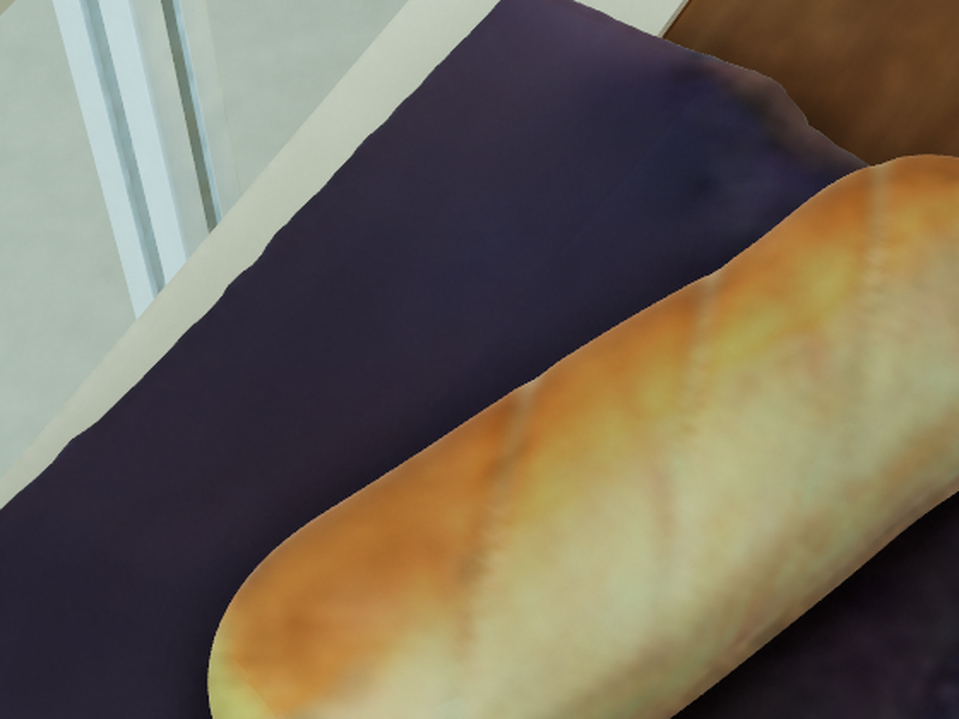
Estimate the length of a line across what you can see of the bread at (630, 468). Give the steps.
Physical size ≈ 3.2 cm
Endpoints: (560, 359), (751, 655)
Apparent size = √((751 - 560)² + (655 - 359)²) = 352 px
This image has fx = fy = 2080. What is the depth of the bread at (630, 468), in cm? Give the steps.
Depth = focal length · physical size / apparent size = 2080 · 3.2 / 352 = 18.9 cm
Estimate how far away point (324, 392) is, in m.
0.221
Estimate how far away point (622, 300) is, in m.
0.227
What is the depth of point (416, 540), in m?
0.179
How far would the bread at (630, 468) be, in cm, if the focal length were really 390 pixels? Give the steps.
Depth = focal length · physical size / apparent size = 390 · 3.2 / 352 = 3.5 cm
